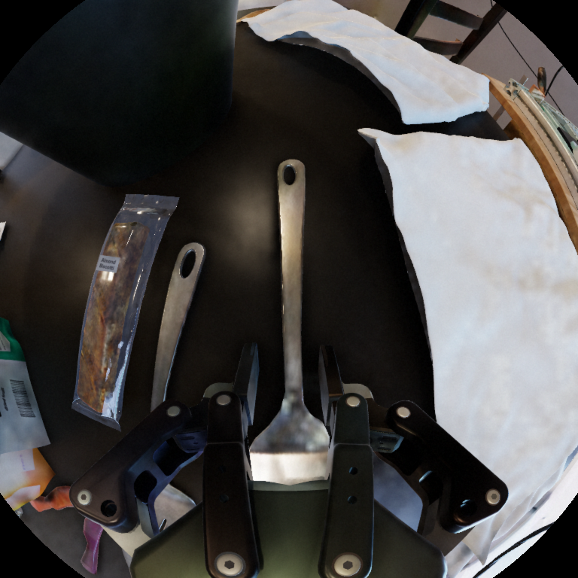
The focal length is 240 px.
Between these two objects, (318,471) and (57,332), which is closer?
(318,471)

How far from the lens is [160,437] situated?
6.4 centimetres

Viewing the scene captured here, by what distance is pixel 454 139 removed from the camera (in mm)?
159

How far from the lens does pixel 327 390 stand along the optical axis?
0.09m

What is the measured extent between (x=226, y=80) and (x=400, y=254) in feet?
0.59

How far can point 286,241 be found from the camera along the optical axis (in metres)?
0.14

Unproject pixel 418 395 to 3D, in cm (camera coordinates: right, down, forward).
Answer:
(8.0, 6.6, 12.6)

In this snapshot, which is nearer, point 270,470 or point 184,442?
point 184,442

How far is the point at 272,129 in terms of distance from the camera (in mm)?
168

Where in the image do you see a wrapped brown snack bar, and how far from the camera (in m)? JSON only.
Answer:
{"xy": [117, 273], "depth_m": 0.120}

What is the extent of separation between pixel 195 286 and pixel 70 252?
135mm

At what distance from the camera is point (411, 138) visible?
0.15 meters

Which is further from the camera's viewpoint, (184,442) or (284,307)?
(284,307)

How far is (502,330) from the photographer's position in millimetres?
119

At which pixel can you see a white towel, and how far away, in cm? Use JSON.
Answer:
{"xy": [424, 74], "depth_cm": 18.4}

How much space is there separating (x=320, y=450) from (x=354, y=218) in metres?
0.14

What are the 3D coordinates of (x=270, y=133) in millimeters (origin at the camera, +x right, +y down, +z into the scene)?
(-15, -124, 166)

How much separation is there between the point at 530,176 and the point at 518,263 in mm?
118

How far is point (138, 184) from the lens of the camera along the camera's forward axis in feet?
0.52
